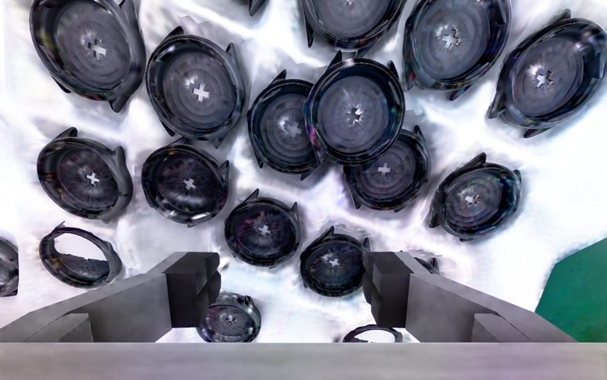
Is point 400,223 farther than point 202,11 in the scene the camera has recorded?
Yes

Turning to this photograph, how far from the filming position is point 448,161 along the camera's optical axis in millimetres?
112

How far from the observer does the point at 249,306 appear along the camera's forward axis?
0.474 ft

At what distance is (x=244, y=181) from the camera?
0.117m

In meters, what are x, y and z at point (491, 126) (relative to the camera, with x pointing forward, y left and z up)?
(0.113, -0.102, 0.034)

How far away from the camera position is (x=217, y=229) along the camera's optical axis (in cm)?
12.7

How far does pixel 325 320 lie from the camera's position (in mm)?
159

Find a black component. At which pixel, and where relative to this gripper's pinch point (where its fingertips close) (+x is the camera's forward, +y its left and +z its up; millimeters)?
(355, 145), offset (25, -31, 52)

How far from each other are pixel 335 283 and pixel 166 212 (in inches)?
4.58

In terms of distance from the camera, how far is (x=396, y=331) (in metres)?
0.155

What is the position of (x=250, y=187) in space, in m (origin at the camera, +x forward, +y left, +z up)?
(0.121, 0.031, 0.002)

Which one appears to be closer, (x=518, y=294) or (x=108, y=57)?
(x=108, y=57)

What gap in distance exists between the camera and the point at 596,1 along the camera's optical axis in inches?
3.58

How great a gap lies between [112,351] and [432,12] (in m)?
0.151

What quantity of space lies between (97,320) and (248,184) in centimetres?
8.0

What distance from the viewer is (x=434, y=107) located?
0.110 meters

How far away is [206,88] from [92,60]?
5.4cm
